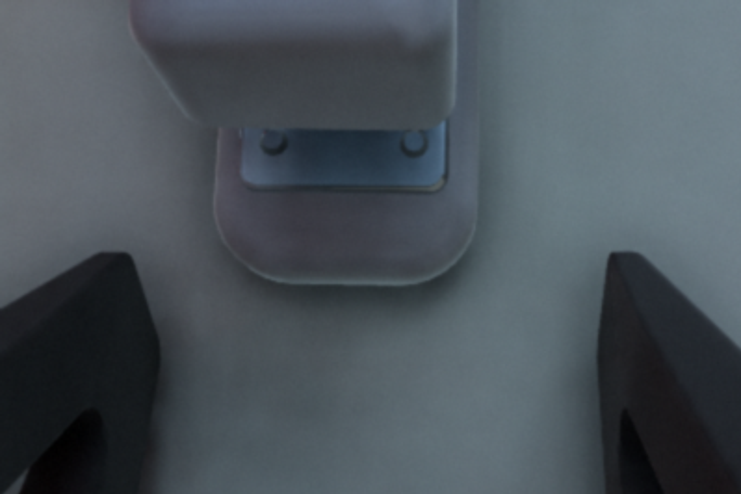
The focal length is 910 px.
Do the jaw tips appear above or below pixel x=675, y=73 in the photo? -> In the photo, the jaw tips are below pixel x=675, y=73.
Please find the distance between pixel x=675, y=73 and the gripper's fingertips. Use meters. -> roughly 0.043 m
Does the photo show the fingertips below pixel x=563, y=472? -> No.
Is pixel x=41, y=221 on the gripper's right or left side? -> Easy: left.
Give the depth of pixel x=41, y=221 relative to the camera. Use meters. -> Looks like 0.098 m.
